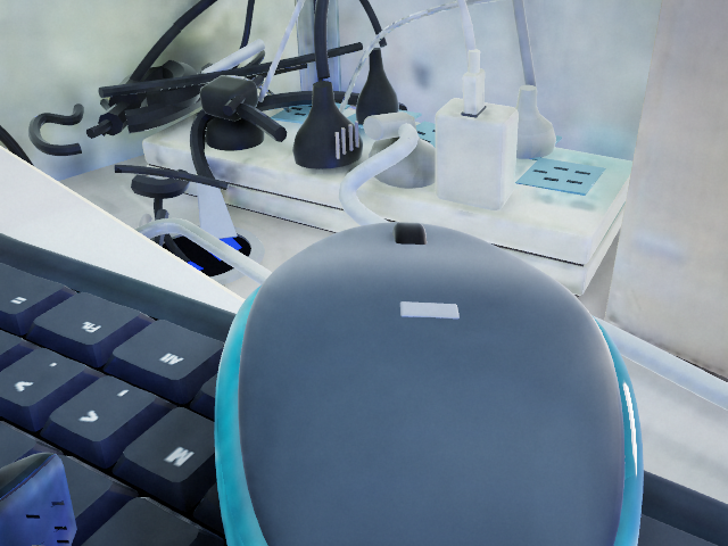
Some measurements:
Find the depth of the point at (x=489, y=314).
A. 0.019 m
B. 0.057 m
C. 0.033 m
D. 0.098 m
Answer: D
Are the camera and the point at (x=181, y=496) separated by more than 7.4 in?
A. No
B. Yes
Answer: A
